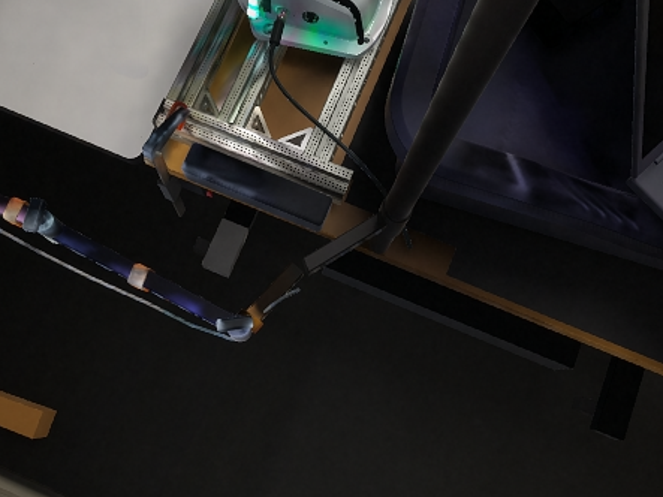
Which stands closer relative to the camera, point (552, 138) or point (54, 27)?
point (552, 138)

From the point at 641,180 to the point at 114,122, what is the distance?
659 mm

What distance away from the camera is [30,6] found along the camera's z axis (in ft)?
2.75

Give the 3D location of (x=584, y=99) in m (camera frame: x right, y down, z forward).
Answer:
(0.272, -0.160, 0.660)

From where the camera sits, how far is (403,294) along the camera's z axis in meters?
1.31

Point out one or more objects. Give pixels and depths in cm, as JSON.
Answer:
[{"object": "long dark block", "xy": [195, 168], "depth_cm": 75.4}]

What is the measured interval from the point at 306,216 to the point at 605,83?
368 millimetres

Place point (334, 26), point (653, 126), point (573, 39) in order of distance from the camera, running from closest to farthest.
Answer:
point (653, 126) < point (573, 39) < point (334, 26)

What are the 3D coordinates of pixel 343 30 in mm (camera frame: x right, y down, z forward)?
(14, -289, 797)

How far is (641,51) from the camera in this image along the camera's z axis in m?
0.51

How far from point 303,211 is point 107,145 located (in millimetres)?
295

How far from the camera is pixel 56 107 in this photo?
0.81 metres

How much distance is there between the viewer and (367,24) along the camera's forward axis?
814 millimetres

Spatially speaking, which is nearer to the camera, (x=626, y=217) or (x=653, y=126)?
(x=653, y=126)

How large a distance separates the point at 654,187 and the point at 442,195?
24.3 centimetres

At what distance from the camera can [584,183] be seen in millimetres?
630

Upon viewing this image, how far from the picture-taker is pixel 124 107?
0.82 metres

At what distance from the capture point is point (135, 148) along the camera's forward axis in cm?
80.2
